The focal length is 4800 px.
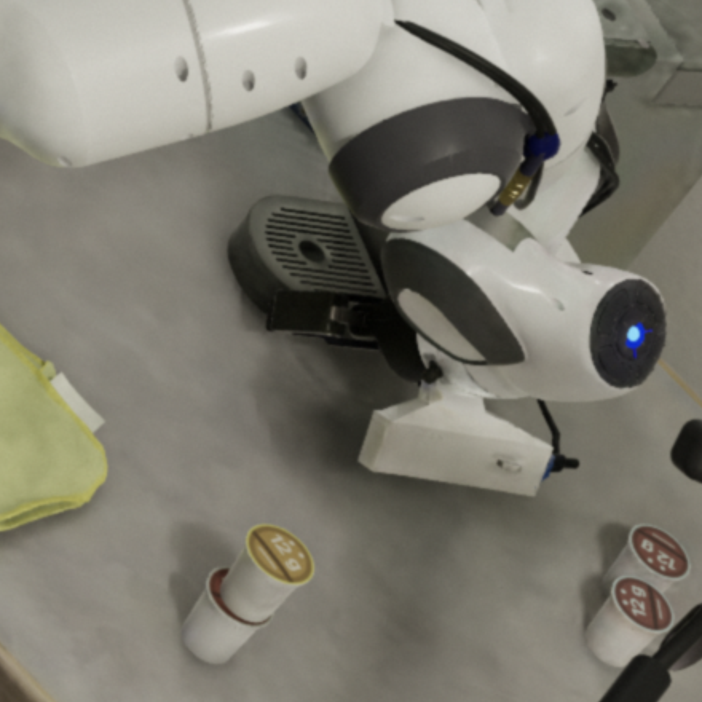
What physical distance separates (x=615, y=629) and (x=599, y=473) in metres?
0.19

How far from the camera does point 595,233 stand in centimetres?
331.7

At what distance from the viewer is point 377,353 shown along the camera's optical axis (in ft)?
10.84

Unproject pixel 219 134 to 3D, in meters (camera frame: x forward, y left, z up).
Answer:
(3.385, 0.093, 0.152)

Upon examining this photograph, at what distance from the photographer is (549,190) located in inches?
117.69

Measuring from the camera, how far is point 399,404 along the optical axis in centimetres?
312.1

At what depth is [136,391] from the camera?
3138 millimetres

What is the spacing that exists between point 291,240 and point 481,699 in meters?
0.37

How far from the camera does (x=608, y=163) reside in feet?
9.86

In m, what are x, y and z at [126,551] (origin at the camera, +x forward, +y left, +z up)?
(3.023, 0.141, -0.126)

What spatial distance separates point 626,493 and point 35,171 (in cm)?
47.1

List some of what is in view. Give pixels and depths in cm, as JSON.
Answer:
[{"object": "drip grille", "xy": [268, 205], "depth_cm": 330.3}]

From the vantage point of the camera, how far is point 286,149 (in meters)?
3.42

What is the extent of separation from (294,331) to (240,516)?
5.64 inches

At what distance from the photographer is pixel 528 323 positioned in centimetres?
298.0
